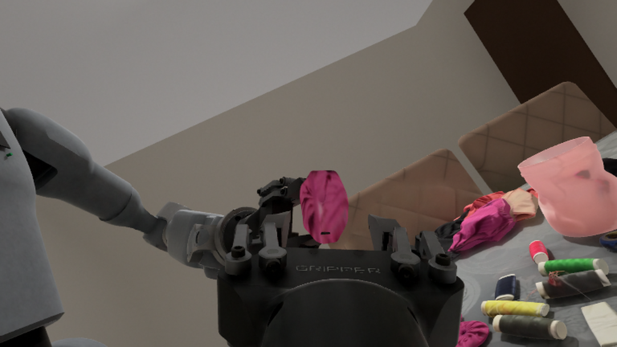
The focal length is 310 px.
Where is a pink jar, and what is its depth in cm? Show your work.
Location: (570, 193)
Edge pixels: (552, 147), (601, 233)
Apparent size = sqrt((601 - 552)**2 + (233 - 147)**2) = 99 px
Physical size ~ 13.8 cm
Distance = focal length * physical size / apparent size = 310 * 13.8 / 99 = 43.2 cm
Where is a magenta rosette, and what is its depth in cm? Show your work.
Location: (324, 214)
Edge pixels: (320, 170), (329, 243)
Apparent size = sqrt((329 - 320)**2 + (243 - 170)**2) = 74 px
Physical size ~ 5.9 cm
Distance = focal length * physical size / apparent size = 310 * 5.9 / 74 = 24.7 cm
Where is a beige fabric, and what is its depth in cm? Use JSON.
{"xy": [525, 200], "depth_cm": 58.9}
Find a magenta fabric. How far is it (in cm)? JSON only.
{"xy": [500, 221], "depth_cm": 56.4}
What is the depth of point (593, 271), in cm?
30.5
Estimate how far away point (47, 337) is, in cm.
31.4
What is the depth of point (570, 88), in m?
0.968
